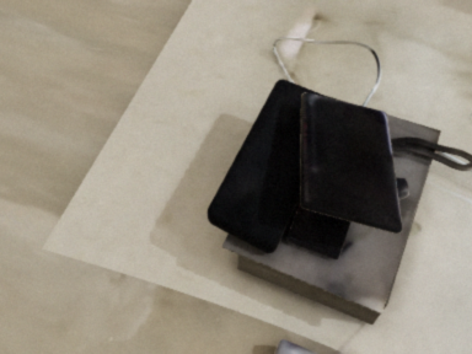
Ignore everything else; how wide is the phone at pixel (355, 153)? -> 89 mm.
